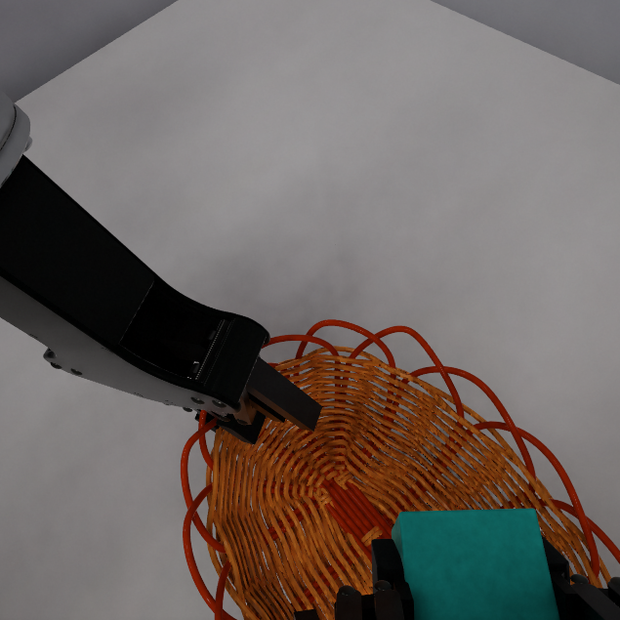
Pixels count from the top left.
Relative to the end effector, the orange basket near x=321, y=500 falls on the left.
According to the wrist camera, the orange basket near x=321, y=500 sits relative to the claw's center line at 2 millimeters up.
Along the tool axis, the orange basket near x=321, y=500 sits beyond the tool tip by 53 millimeters.
